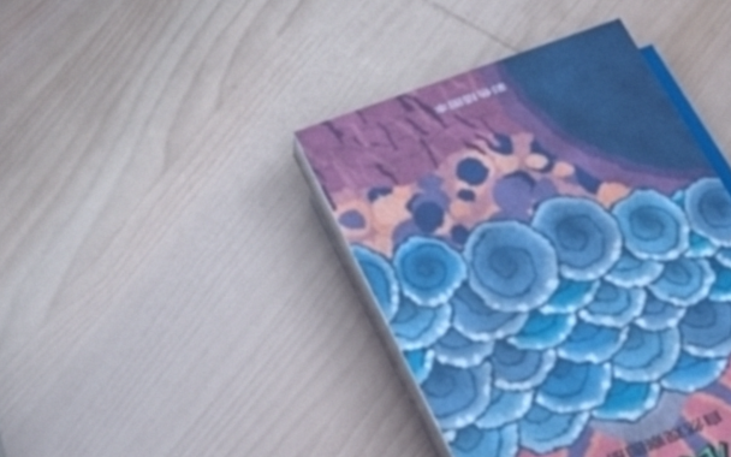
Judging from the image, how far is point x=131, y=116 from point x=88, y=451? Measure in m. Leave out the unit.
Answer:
0.169
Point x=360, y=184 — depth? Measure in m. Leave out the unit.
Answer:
0.792
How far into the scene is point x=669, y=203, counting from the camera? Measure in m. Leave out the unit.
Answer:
0.794
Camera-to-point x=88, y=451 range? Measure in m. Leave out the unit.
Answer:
0.779
